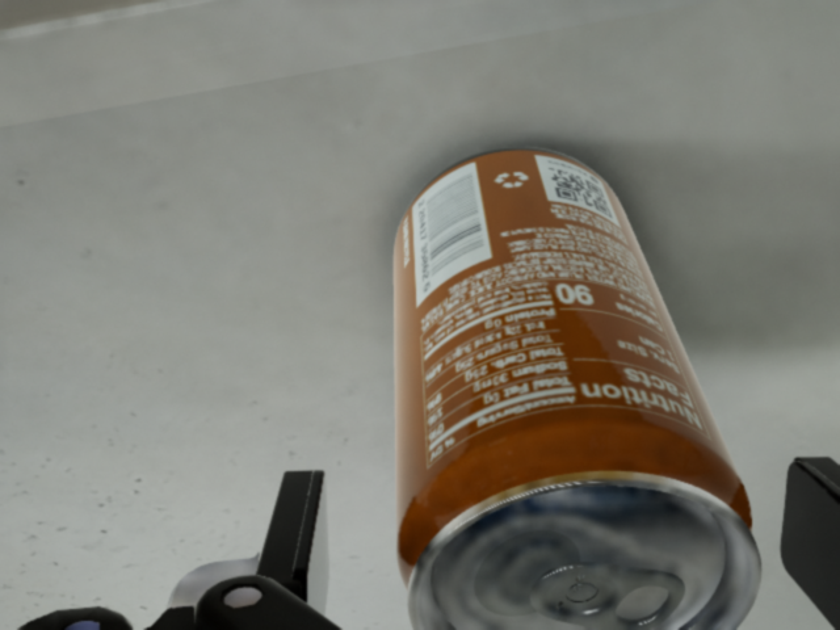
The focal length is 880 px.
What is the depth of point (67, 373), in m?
0.239
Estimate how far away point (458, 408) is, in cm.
13.7
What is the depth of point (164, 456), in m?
0.259
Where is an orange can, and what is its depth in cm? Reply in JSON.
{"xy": [601, 421], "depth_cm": 12.5}
